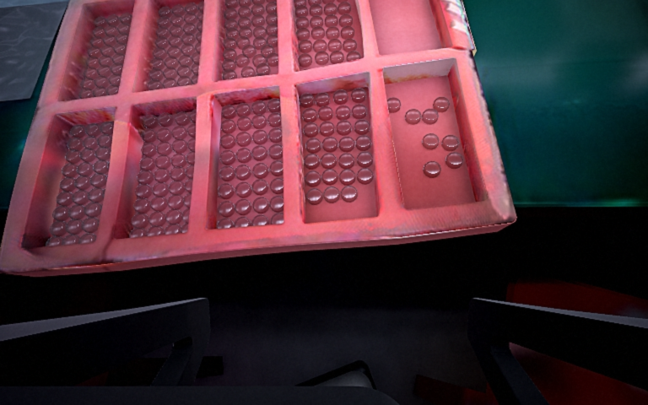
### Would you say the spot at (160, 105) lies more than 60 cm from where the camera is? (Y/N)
N

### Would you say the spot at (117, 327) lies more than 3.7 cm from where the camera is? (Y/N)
Y

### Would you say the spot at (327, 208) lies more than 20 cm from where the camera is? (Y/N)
Y

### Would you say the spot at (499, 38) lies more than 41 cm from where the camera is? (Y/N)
N

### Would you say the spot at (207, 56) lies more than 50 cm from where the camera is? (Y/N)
N

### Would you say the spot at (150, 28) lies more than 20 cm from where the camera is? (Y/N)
Y

